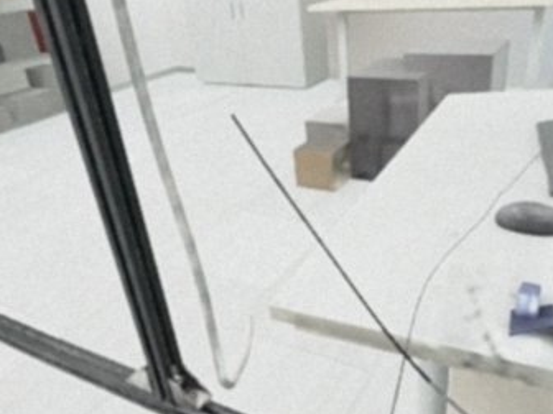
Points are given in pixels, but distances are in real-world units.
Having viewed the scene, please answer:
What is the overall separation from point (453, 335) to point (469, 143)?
1.967 feet

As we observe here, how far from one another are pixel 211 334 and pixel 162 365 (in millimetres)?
44

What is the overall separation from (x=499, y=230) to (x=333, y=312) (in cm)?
29.2

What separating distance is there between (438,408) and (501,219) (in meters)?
0.280

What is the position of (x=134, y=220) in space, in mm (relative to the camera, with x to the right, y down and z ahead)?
(-96, 10, 356)

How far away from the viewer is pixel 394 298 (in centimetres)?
59.4

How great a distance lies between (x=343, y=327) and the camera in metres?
0.573

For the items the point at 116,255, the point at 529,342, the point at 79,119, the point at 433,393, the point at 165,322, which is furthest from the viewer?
the point at 433,393

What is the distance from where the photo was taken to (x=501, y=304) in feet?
1.835

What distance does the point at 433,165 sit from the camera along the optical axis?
0.940m

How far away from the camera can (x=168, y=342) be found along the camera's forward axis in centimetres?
40.1

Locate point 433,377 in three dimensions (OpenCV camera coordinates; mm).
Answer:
(180, 195, 567)

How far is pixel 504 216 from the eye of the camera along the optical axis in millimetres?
699

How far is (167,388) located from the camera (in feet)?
1.328

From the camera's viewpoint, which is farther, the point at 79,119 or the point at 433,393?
the point at 433,393

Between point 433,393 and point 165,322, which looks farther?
point 433,393

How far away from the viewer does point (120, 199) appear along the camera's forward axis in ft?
1.112
